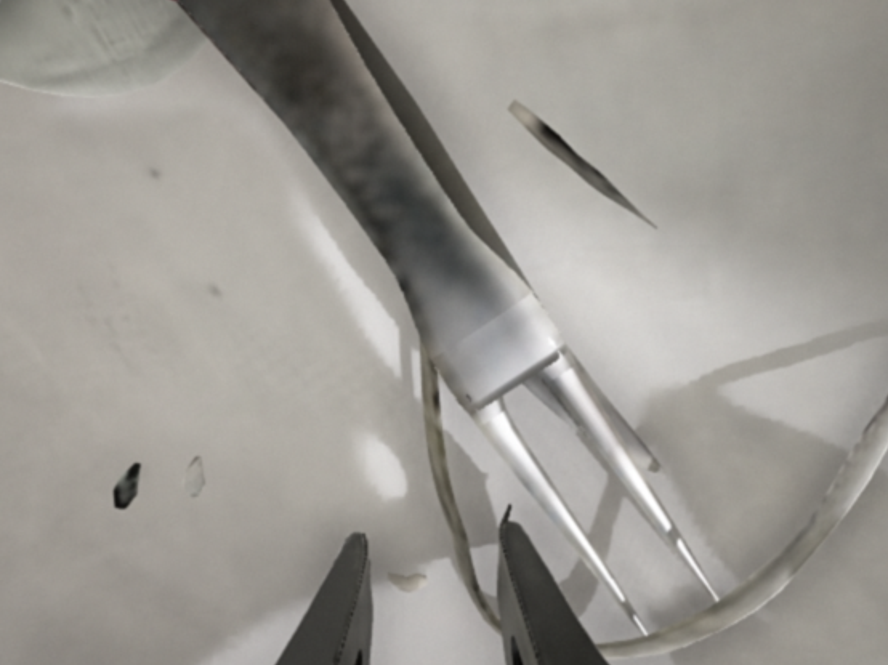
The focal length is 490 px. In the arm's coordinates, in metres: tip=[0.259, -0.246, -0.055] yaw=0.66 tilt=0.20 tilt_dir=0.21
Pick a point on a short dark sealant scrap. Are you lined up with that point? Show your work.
Short dark sealant scrap: at (600, 180)
Where the gripper would land: (428, 516)
Offset right in the picture ≈ 0.029 m
Offset up in the picture ≈ 0.067 m
Picture right, in the arm's axes = (cos(yaw), sin(yaw)) = (cos(0.66), sin(0.66)) = (0.790, 0.613)
Picture up, in the arm's axes = (-sin(yaw), cos(yaw)) = (-0.613, 0.790)
Move = offset right × picture right + offset up × picture up = 0.029 × (0.790, 0.613) + 0.067 × (-0.613, 0.790) = (-0.018, 0.071) m
Target = tip + move = (0.259, -0.246) + (-0.018, 0.071) = (0.241, -0.175) m
Distance to move = √((-0.018)² + 0.071²) = 0.073 m
Lined up (within 0.02 m)? 0.073 ≥ 0.02, so no
